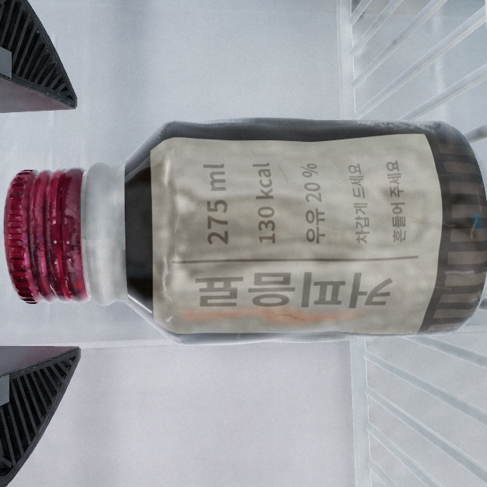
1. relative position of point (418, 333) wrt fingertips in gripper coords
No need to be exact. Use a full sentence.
I can touch point (418, 333) with my fingertips by moving 0.11 metres to the right, 0.03 metres down and 0.01 metres forward.
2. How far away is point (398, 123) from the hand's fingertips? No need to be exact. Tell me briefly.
Distance from the fingertips to point (398, 123): 0.11 metres.
